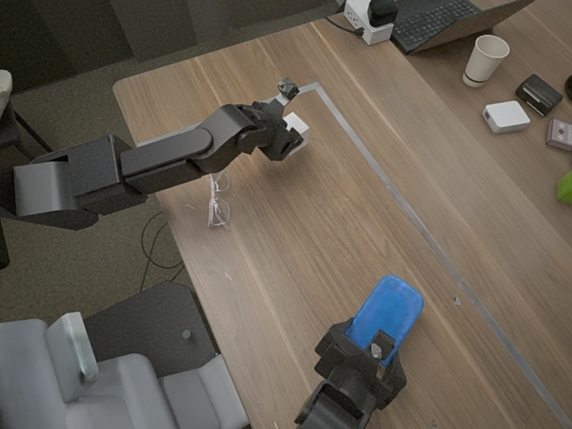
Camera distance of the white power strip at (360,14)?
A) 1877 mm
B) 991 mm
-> B
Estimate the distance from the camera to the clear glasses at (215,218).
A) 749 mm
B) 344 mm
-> A
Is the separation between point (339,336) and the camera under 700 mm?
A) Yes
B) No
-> A
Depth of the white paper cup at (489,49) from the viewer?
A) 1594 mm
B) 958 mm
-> B
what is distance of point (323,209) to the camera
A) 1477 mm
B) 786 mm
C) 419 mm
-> B
